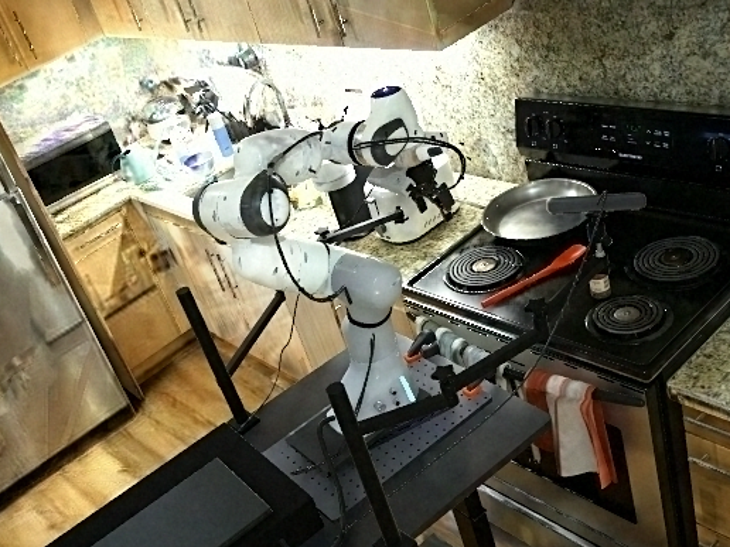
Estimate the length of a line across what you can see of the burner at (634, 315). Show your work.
Physical size ≈ 14.7 cm
Opposite edges: (594, 321), (663, 311)
Size in pixels = √((663 − 594)² + (321 − 311)²) = 70 px
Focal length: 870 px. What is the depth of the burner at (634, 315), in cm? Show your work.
Distance = focal length × physical size ÷ size in pixels = 870 × 14.7 ÷ 70 = 182.7 cm
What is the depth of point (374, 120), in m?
1.820
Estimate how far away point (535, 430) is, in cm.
182.5
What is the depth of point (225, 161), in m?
3.728
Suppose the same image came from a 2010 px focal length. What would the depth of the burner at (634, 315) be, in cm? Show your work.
Distance = focal length × physical size ÷ size in pixels = 2010 × 14.7 ÷ 70 = 422.1 cm
